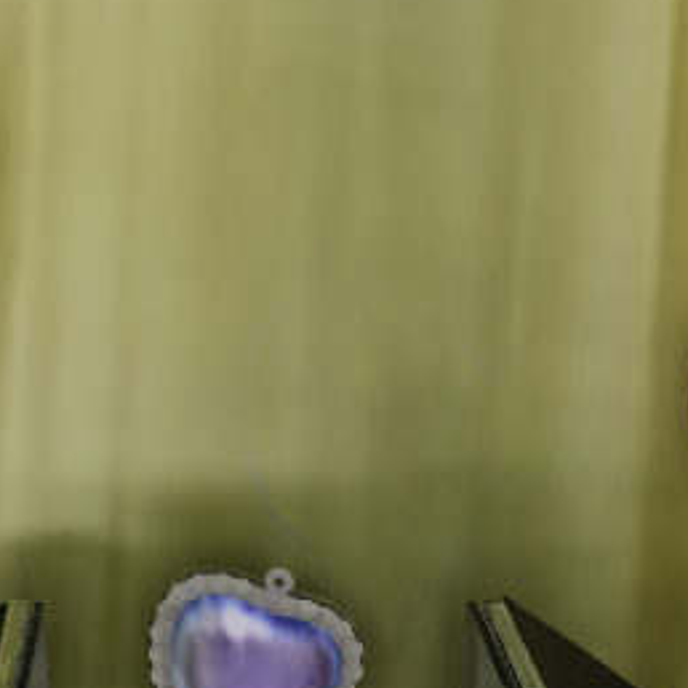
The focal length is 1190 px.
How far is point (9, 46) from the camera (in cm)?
18.3
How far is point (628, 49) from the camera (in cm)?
18.4
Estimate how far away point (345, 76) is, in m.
0.184
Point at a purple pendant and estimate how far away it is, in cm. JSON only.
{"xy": [236, 673], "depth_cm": 18.0}
